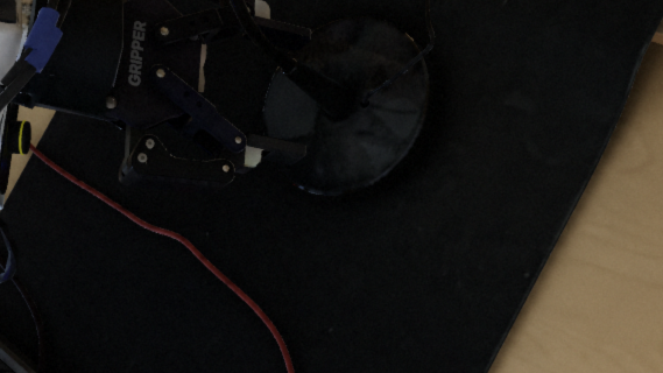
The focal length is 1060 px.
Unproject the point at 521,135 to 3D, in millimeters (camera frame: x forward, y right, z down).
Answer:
(626, 113, -30)

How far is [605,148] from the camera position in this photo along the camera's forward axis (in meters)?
0.60

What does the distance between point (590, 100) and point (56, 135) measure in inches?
16.16

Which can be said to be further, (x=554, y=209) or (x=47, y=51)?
(x=554, y=209)

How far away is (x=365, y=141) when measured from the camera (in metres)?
0.65

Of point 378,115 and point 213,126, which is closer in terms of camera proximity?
point 213,126

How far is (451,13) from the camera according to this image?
25.91 inches

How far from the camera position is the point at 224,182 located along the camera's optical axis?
23.25 inches

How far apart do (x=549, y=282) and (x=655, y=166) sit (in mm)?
88

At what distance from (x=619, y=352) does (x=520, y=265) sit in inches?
2.91

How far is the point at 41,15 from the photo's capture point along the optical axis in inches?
18.59

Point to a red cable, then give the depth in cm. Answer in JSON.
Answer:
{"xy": [108, 201], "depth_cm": 75.6}

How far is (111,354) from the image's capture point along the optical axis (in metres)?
0.72

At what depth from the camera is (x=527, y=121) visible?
626 mm

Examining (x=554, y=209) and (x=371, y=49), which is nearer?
(x=554, y=209)

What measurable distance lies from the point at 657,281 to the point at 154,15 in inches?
12.42

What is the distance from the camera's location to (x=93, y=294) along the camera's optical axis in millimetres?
747

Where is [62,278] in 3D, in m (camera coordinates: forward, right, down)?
(0.765, -0.193, 0.065)
